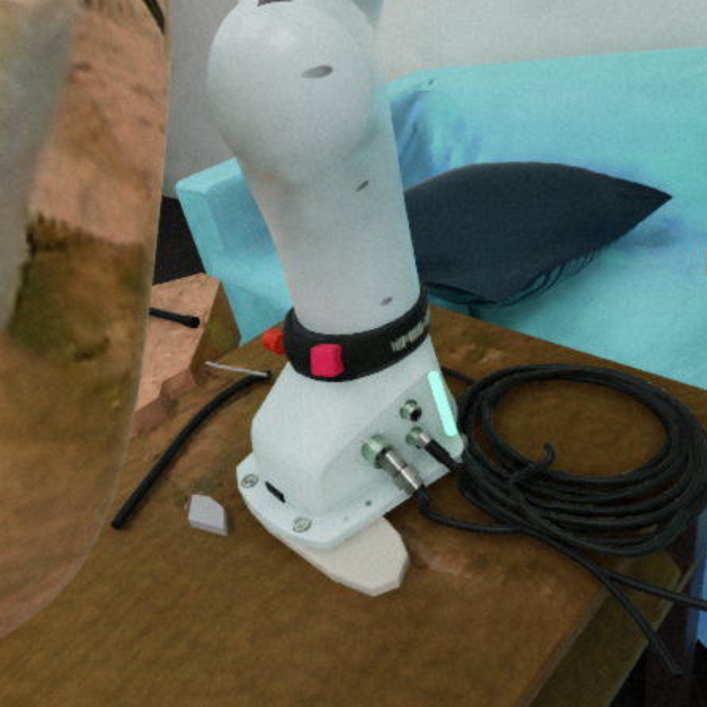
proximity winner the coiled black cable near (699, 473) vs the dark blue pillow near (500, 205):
The coiled black cable.
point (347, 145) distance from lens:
32.7 cm.
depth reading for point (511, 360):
64.7 cm.
